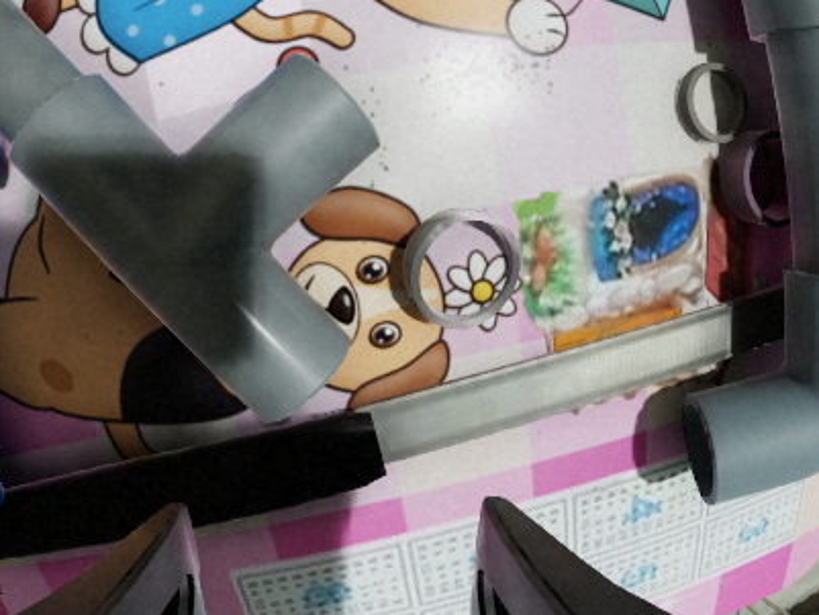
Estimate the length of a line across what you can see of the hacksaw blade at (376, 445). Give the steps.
True span ≈ 1.9 cm
Edges: (365, 402), (384, 476)
Apparent span = √((384 - 365)² + (476 - 402)²) = 76 px
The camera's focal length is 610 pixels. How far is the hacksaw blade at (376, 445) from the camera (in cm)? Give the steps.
Distance from the camera = focal length · true span / apparent span = 610 · 1.9 / 76 = 15.2 cm
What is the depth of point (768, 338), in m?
0.155
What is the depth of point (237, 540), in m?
0.163
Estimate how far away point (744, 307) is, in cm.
15.1
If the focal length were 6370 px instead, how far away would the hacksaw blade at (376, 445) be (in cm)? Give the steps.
Distance from the camera = focal length · true span / apparent span = 6370 · 1.9 / 76 = 159.2 cm
